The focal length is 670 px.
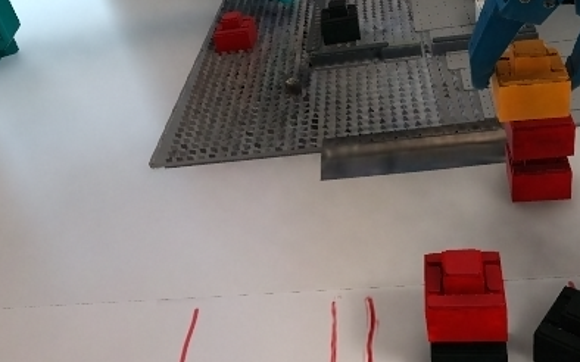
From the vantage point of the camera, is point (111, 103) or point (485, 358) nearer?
point (485, 358)

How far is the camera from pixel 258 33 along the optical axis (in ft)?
2.06

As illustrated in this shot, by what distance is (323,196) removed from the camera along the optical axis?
0.42 m

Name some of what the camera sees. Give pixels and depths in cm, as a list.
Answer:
- yellow-orange block [540,90]: 30.3 cm
- red block [449,308]: 26.8 cm

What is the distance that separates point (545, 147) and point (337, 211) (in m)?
0.12

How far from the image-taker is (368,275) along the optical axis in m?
0.36

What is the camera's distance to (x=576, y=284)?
12.85 inches

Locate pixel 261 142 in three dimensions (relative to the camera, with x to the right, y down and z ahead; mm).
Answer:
(-20, -28, 478)

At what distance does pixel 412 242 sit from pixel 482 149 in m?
0.09

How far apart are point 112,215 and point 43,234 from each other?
0.152ft

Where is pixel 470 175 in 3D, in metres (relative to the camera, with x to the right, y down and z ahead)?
(0.111, -0.003, 0.406)

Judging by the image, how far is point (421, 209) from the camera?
391mm

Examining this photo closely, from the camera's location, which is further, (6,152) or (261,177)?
(6,152)

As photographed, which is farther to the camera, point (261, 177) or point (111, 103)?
point (111, 103)

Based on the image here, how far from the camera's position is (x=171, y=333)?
0.36m

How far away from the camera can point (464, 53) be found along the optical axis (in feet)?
1.70

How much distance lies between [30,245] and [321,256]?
7.75 inches

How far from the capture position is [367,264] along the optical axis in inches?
14.41
